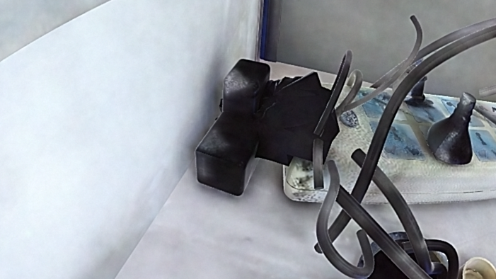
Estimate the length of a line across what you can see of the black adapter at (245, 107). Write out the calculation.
Real span ≈ 8.7 cm
Edge pixels: (213, 188), (263, 63)
Apparent span = √((263 - 213)² + (188 - 63)²) = 135 px
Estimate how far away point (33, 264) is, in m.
0.082
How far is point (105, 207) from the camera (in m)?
0.119
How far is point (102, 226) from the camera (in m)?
0.119
